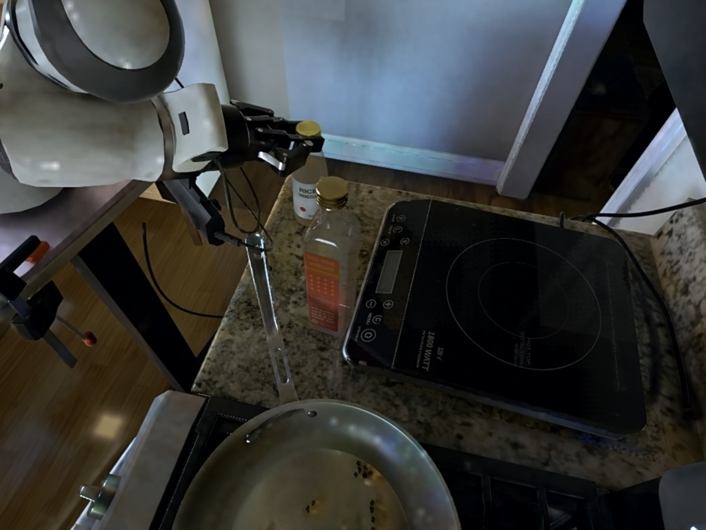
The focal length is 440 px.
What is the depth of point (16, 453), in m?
1.329
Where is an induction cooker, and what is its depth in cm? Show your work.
Position in the image: (521, 282)
Opposite edges: (366, 271), (637, 346)
Size in pixels = sqrt((637 - 366)^2 + (346 - 271)^2) = 281 px
True size: about 35.7 cm
Depth = focal length * true size / size in pixels = 440 * 35.7 / 281 = 55.9 cm
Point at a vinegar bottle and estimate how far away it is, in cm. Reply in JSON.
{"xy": [332, 277], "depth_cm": 48.4}
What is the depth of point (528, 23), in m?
1.541
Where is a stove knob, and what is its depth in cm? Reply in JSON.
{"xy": [101, 502], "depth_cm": 46.1}
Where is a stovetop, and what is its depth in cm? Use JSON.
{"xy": [493, 472], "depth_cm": 49.0}
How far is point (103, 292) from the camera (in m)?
0.893
